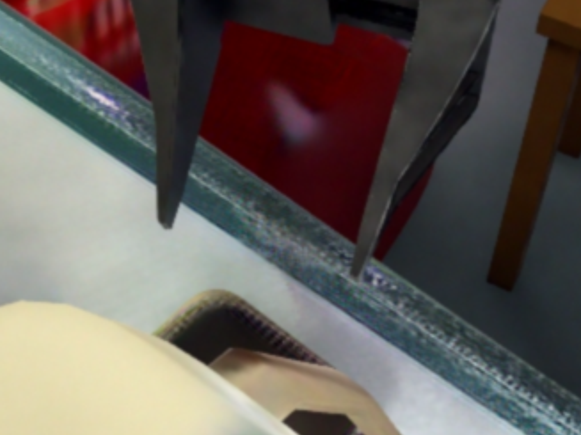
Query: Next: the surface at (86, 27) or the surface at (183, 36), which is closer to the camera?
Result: The surface at (183, 36)
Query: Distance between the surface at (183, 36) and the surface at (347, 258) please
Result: Roughly 142 millimetres
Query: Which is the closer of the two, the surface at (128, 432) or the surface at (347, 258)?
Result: The surface at (128, 432)
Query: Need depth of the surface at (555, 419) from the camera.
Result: Roughly 444 millimetres
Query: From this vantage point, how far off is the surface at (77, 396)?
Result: Roughly 186 millimetres
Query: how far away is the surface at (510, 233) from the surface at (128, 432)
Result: Roughly 1100 millimetres
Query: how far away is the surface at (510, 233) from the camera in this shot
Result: Roughly 1254 millimetres
